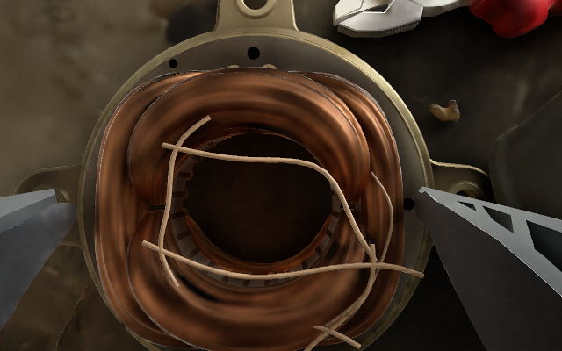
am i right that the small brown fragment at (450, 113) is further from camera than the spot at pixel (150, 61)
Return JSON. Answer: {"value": true}
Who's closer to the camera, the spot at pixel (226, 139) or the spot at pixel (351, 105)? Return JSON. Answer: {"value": "spot at pixel (351, 105)"}
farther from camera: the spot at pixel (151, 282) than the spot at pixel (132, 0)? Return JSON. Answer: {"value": false}
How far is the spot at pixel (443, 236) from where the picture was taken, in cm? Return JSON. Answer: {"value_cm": 9.7}
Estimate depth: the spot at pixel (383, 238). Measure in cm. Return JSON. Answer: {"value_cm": 11.1}
